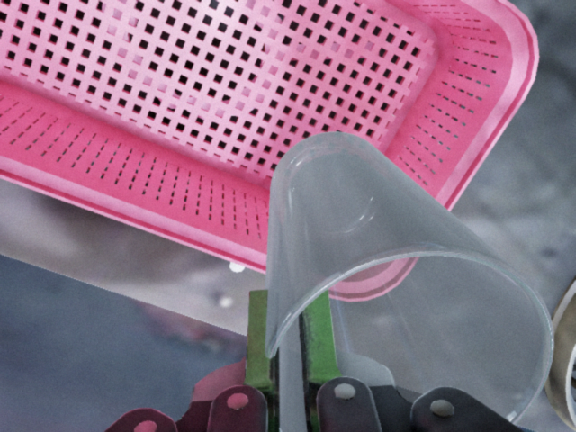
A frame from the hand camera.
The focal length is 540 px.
| measured depth of the pink plastic basket seen at x=457, y=16 | 0.218m |
| the surface at x=250, y=12 to the pink plastic basket seen at x=457, y=16 dist | 0.086m |
| the surface at x=454, y=182 range from camera | 0.227m |
| depth of the surface at x=434, y=51 | 0.250m |
| 3D dist the surface at x=434, y=51 to the surface at x=77, y=264 | 0.206m |
| the surface at x=77, y=264 depth | 0.283m |
| the surface at x=130, y=419 range from camera | 0.111m |
